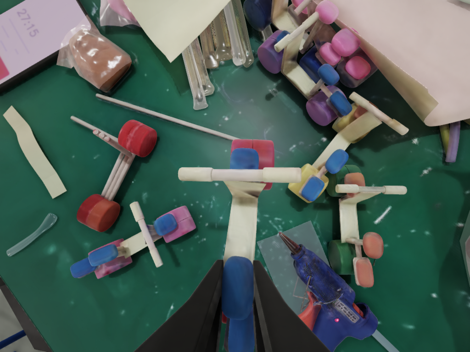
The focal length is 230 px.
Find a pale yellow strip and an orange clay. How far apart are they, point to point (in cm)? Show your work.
Pale yellow strip: at (32, 153), depth: about 24.6 cm
Orange clay: at (102, 68), depth: about 23.5 cm
Gap across the image: about 12.0 cm
Depth gap = 24.6 - 23.5 = 1.1 cm
Straight-line distance = sqrt(gap across the image^2 + depth gap^2) = sqrt(12.0^2 + 1.1^2) = 12.1 cm
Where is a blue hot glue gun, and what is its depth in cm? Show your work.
Position in the image: (328, 301)
Opposite edges: (301, 306), (336, 273)
Size in pixels = sqrt((336 - 301)^2 + (306 - 273)^2) = 48 px
Physical size: about 4.6 cm
Distance = focal length * physical size / size in pixels = 230 * 4.6 / 48 = 22.0 cm
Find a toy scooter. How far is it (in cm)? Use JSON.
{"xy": [239, 337], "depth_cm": 11.3}
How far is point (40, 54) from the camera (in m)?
0.25
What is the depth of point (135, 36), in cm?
26.3
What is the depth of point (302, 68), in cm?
24.5
